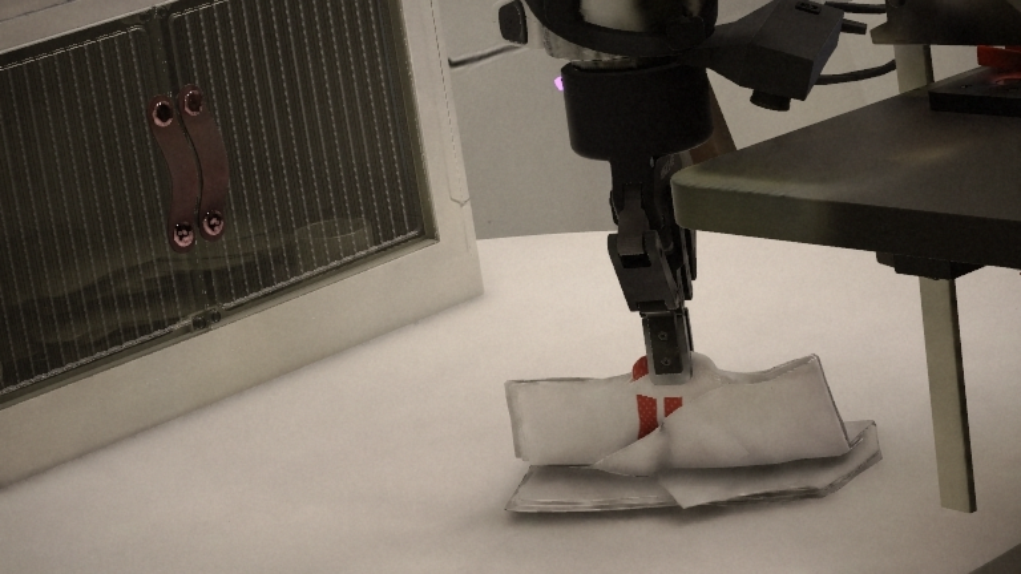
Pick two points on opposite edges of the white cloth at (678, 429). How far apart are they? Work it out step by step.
True size ≈ 19.9 cm
Edge pixels: (511, 435), (876, 424)
Size in pixels = √((876 − 511)² + (435 − 424)²) = 365 px
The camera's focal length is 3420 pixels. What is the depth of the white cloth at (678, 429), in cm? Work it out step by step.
Depth = focal length × true size / size in pixels = 3420 × 19.9 / 365 = 186.5 cm
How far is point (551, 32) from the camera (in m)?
1.740
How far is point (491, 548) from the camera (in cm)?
179.5
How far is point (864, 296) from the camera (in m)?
2.150
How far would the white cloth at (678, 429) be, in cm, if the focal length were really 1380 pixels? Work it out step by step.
Depth = focal length × true size / size in pixels = 1380 × 19.9 / 365 = 75.2 cm
